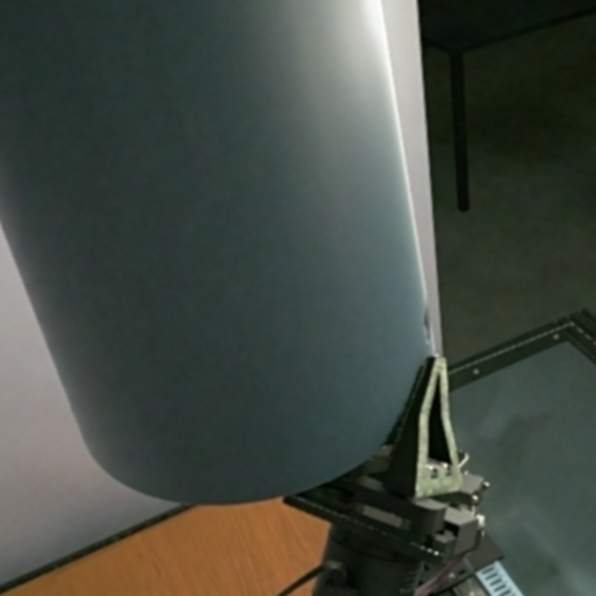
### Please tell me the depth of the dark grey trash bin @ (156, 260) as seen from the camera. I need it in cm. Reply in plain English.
The range from the camera to the dark grey trash bin @ (156, 260) is 33.2 centimetres.

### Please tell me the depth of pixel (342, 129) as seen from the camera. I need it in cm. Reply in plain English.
The range from the camera to pixel (342, 129) is 33.4 centimetres.

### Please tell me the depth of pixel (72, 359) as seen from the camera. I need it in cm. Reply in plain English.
The range from the camera to pixel (72, 359) is 39.2 centimetres.

